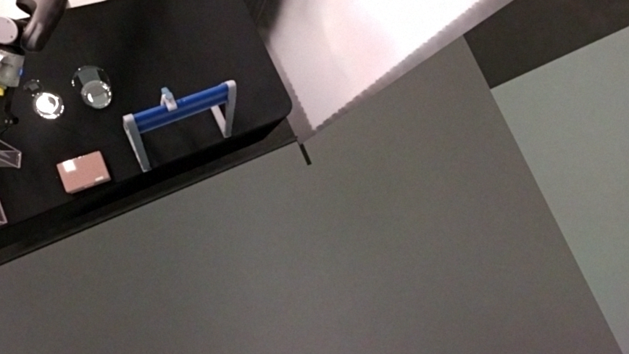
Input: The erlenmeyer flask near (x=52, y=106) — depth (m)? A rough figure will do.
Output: 0.93 m.
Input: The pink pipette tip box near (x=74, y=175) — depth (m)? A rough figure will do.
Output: 0.93 m.
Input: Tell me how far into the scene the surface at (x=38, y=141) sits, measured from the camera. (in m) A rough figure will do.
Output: 0.95 m.
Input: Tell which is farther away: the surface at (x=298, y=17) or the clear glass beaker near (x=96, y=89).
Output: The surface at (x=298, y=17).
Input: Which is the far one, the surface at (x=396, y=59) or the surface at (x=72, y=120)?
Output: The surface at (x=396, y=59).
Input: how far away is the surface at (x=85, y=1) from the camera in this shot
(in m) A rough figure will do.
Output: 1.49 m.
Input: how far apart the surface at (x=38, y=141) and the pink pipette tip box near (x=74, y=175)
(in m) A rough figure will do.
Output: 0.17 m.
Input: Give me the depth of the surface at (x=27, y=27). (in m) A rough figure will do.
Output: 0.69 m.
